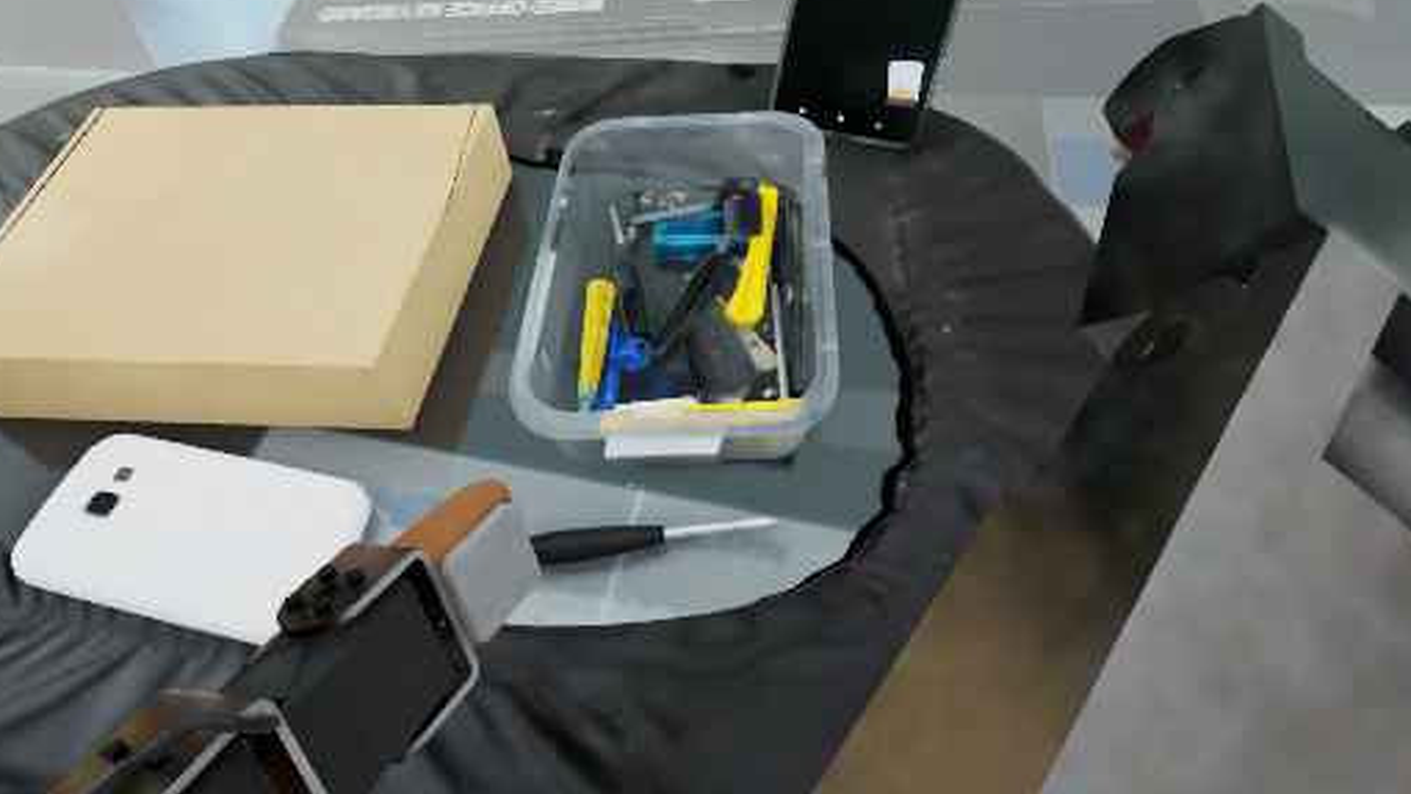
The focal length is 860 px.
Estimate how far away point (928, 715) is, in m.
0.06
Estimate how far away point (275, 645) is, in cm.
16.5
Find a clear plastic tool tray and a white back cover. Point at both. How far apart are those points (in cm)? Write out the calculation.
Clear plastic tool tray: at (648, 153), depth ≈ 41.2 cm
White back cover: at (197, 562), depth ≈ 30.8 cm
Offset in the image plane ≈ 23.1 cm
Depth offset = 41.2 - 30.8 = 10.4 cm
Distance = √(offset in the image plane² + depth offset²) = √(23.1² + 10.4²) = 25.3 cm
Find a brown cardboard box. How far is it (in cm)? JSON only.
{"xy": [289, 269], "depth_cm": 35.0}
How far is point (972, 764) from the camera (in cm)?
5.4
